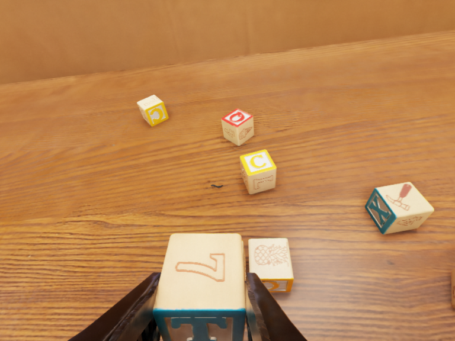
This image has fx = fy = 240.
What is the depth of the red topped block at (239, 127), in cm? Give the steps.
Actual span ≈ 4.1 cm
Edges: (228, 113), (248, 139)
Span in the image = √((248 - 228)² + (139 - 113)²) = 33 px
Depth = focal length × actual span / span in the image = 240 × 4.1 / 33 = 29.8 cm
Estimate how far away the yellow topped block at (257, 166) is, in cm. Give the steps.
Actual span ≈ 4.1 cm
Edges: (253, 152), (264, 190)
Span in the image = √((264 - 253)² + (190 - 152)²) = 40 px
Depth = focal length × actual span / span in the image = 240 × 4.1 / 40 = 24.6 cm
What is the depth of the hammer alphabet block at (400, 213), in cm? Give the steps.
Actual span ≈ 3.9 cm
Edges: (395, 184), (403, 230)
Span in the image = √((403 - 395)² + (230 - 184)²) = 47 px
Depth = focal length × actual span / span in the image = 240 × 3.9 / 47 = 19.9 cm
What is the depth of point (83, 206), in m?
0.26
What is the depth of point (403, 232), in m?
0.20
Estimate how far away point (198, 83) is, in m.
0.43
